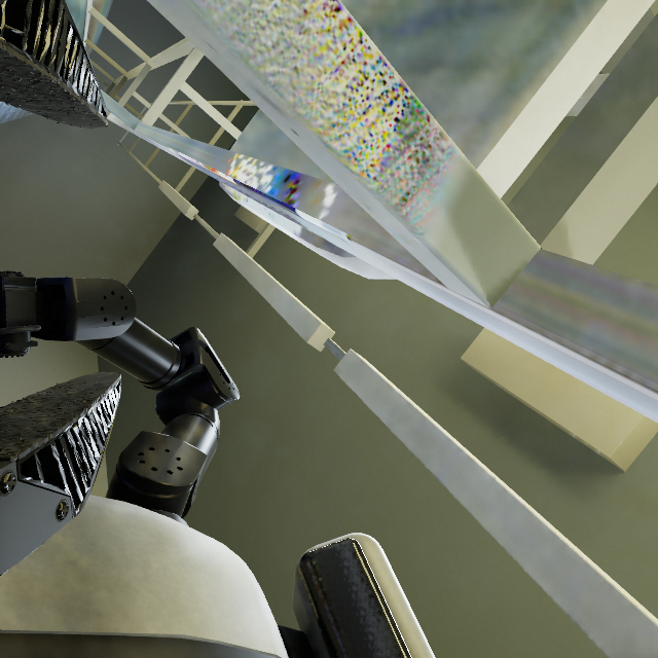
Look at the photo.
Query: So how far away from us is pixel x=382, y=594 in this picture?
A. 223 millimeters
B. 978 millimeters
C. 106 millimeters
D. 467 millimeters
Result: D
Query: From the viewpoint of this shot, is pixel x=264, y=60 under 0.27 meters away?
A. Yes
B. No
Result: A
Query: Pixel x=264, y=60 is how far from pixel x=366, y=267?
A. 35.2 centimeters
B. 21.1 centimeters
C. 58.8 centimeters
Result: A
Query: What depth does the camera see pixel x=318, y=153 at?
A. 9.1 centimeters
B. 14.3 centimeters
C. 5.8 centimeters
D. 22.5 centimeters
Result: D
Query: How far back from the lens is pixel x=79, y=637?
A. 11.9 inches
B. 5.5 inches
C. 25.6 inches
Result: A
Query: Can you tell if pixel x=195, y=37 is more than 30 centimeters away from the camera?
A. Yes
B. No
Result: B
